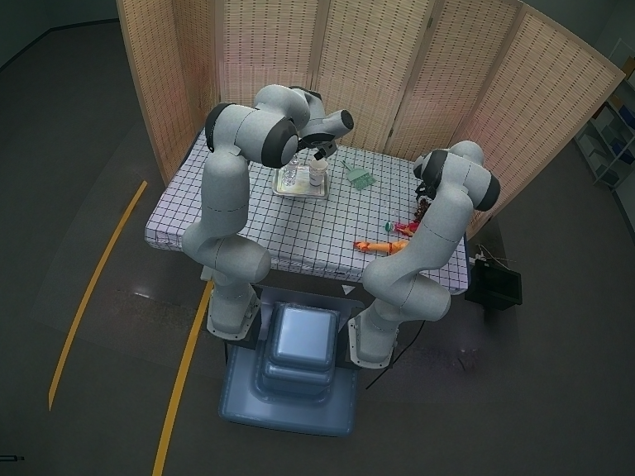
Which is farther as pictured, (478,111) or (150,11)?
(478,111)

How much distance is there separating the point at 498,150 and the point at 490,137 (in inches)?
3.46

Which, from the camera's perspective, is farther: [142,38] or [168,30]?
[168,30]

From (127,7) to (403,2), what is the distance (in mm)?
1211

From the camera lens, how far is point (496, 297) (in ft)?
6.299

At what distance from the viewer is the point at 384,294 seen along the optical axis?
0.824 meters

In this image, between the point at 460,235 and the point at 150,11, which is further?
the point at 150,11

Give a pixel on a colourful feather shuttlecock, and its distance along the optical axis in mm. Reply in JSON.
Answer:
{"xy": [408, 229], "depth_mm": 1368}

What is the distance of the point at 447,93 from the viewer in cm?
148.4

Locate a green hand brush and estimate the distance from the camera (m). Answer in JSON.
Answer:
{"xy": [359, 175], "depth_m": 1.528}

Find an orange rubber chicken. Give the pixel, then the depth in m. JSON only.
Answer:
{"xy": [390, 249], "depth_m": 1.282}

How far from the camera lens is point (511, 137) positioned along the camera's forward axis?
1.543 meters

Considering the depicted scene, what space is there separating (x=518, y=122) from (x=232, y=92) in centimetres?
154.0

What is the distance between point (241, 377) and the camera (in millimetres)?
1378

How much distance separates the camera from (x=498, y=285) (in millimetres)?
2172

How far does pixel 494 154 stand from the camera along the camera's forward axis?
168.3 cm

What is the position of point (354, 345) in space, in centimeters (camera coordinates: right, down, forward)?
(12.6, 37.0, 108.1)

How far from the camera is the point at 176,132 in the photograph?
1964 millimetres

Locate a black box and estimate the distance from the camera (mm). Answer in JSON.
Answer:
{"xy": [498, 281], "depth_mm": 2135}

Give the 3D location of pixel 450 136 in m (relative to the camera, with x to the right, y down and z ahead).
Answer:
(0.798, -0.609, 1.800)

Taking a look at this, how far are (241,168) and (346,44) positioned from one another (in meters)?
1.075
